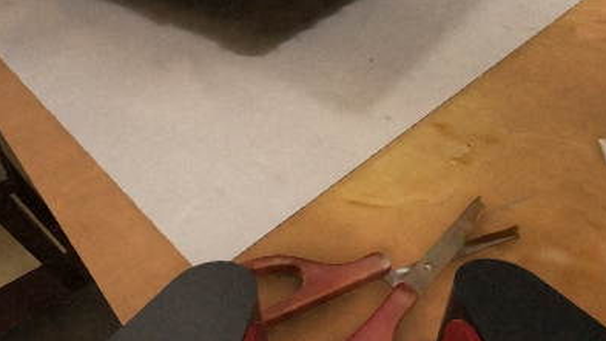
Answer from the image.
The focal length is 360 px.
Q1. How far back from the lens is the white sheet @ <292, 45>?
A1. ~30.3 cm

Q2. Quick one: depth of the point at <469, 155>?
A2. ~20.4 cm

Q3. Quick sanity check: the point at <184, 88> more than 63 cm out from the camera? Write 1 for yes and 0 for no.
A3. 0

